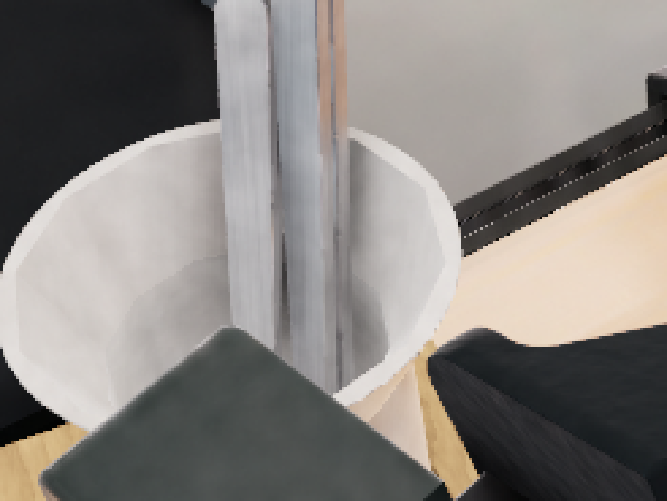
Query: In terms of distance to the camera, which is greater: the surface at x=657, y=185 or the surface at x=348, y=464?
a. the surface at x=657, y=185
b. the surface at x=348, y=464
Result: a
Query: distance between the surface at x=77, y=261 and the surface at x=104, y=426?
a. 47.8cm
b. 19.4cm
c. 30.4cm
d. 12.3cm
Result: b
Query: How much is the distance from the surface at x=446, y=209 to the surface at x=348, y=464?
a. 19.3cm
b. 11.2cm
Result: a
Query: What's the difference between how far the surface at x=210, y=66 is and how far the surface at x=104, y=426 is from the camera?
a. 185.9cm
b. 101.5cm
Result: b
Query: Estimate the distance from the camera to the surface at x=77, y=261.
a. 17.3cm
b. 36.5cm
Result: b
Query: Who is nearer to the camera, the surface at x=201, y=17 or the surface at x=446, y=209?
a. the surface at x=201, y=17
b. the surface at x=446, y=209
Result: b
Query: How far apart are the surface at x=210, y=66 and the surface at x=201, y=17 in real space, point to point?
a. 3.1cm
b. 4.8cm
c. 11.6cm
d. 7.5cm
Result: b
